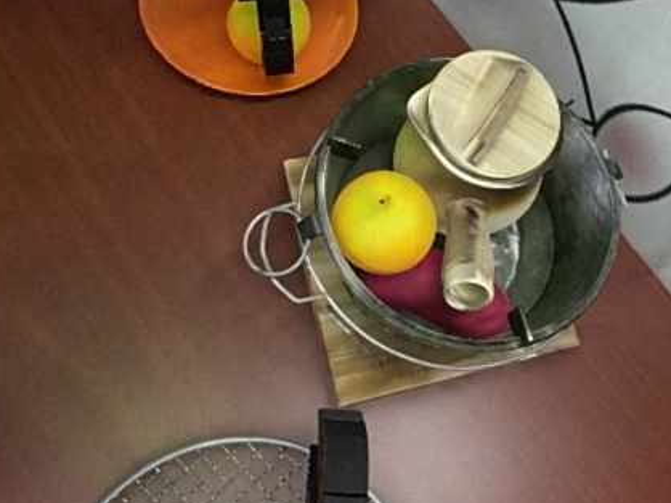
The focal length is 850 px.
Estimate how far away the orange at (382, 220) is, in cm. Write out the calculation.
Actual size: about 7.2 cm
Endpoints: (360, 176), (407, 269)
Size in pixels = sqrt((407 - 360)^2 + (269 - 176)^2) = 104 px
Depth = focal length * actual size / size in pixels = 850 * 7.2 / 104 = 58.8 cm
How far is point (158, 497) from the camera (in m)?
0.62
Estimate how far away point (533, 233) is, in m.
0.70
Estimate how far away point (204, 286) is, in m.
0.70
